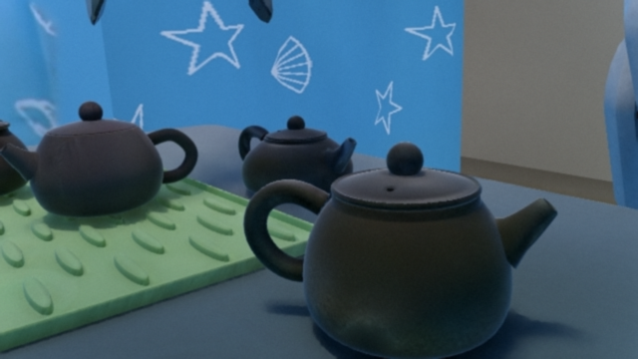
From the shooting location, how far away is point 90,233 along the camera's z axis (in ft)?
0.99

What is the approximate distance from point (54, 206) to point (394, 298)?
24.1cm

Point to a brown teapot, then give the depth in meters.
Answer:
(407, 256), 0.165 meters

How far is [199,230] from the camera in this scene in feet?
1.02

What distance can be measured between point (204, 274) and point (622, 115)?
0.34 meters

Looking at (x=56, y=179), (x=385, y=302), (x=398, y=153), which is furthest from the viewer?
(x=56, y=179)

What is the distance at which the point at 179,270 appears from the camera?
254 millimetres

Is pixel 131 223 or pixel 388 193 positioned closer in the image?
pixel 388 193

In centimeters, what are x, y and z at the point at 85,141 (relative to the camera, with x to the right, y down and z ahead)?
(-13.9, -2.3, 31.8)

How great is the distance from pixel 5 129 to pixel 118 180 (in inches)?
5.60

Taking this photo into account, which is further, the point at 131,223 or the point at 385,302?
the point at 131,223

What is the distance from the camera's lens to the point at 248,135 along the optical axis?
42.2 cm

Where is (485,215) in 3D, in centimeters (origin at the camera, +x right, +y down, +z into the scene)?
(5.7, 1.2, 18.1)

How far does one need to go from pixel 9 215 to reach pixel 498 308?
12.74 inches

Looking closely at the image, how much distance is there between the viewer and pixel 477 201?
0.590ft

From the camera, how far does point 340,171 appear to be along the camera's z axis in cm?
37.0

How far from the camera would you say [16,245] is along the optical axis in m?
0.29

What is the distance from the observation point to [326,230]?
184 mm
